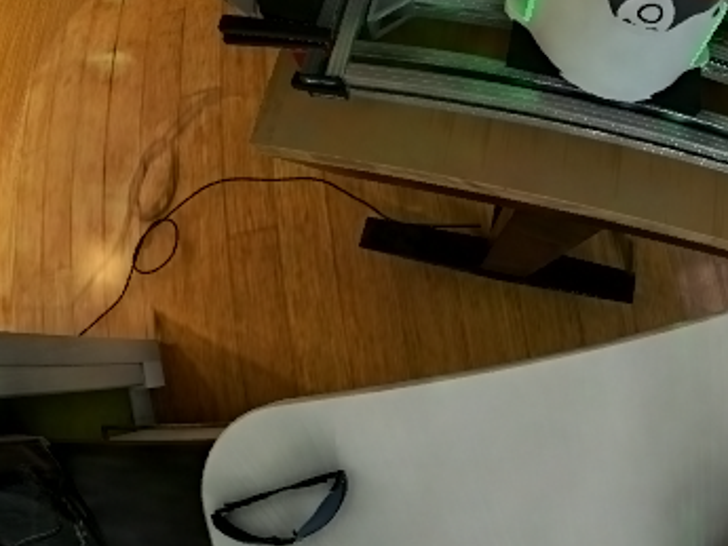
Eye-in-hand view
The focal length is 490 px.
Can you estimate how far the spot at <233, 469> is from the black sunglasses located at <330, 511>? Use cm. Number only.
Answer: 10.2
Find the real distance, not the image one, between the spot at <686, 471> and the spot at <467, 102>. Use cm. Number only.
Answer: 38.3
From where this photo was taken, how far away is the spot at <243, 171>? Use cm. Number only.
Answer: 123.4
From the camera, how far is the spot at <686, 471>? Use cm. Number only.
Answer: 34.2
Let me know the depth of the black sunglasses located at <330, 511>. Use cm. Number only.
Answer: 37.5
